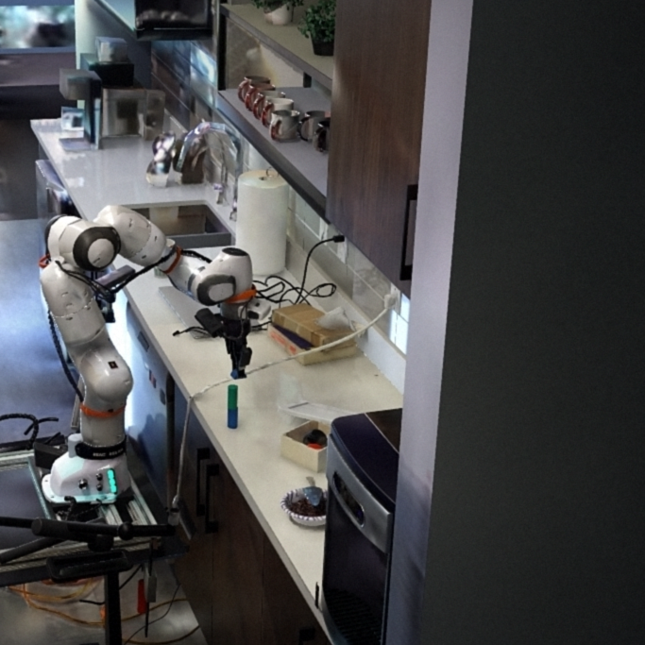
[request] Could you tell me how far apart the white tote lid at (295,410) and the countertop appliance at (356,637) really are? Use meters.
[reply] around 0.98 m
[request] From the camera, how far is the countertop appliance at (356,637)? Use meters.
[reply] around 2.64 m
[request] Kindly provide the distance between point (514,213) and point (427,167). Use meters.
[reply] around 0.15 m
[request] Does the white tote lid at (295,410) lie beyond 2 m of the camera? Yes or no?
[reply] yes
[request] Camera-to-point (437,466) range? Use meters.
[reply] around 2.06 m
